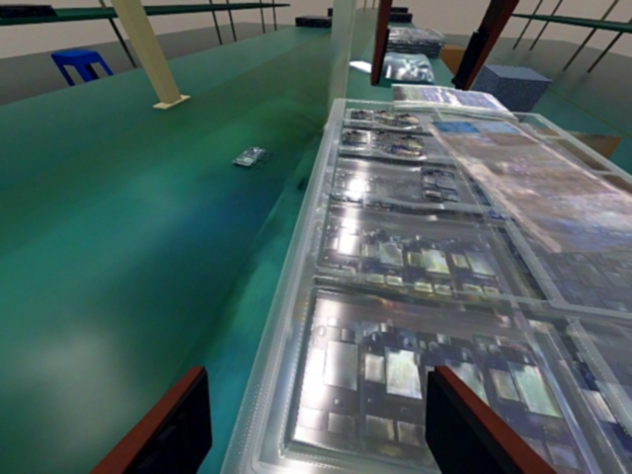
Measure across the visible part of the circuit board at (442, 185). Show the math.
Real size ≈ 3.4 cm
Endpoints: (421, 185), (455, 185)
Apparent size = 455 - 421 = 34 px
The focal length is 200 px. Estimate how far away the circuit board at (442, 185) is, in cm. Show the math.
Depth = focal length × real size / apparent size = 200 × 3.4 / 34 = 20.0 cm
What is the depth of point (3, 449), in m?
0.131
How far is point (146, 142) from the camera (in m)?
0.399
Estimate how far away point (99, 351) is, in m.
0.168
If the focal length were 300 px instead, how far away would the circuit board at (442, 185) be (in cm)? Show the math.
Depth = focal length × real size / apparent size = 300 × 3.4 / 34 = 30.0 cm
